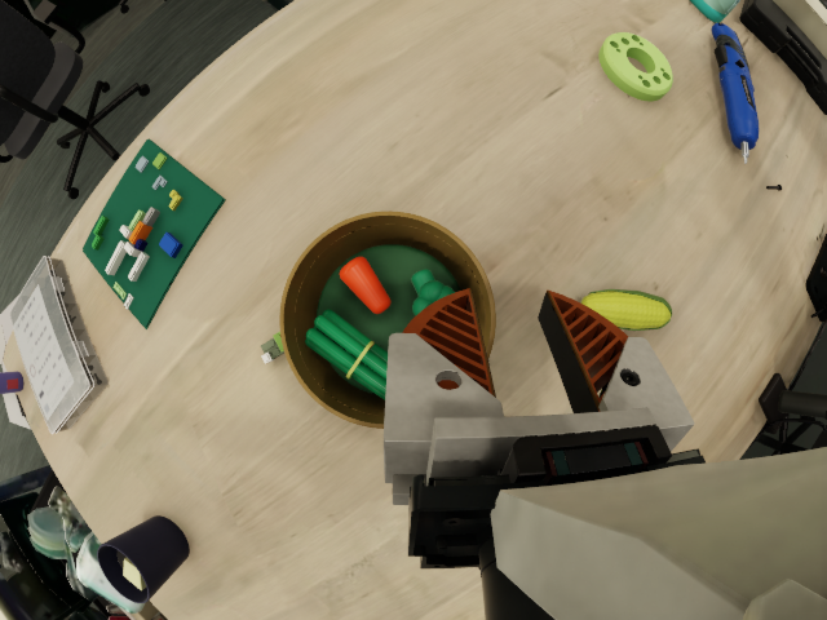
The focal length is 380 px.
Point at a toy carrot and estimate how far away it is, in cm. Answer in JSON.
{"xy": [361, 270], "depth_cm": 24.5}
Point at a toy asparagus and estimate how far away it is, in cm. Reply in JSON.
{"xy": [343, 355], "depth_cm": 24.6}
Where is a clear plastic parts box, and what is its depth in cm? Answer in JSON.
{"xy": [53, 333], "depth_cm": 30.8}
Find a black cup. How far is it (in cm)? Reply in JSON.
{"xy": [155, 558], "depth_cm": 26.1}
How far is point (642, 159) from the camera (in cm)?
31.9
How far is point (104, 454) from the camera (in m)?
0.33
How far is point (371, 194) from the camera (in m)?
0.33
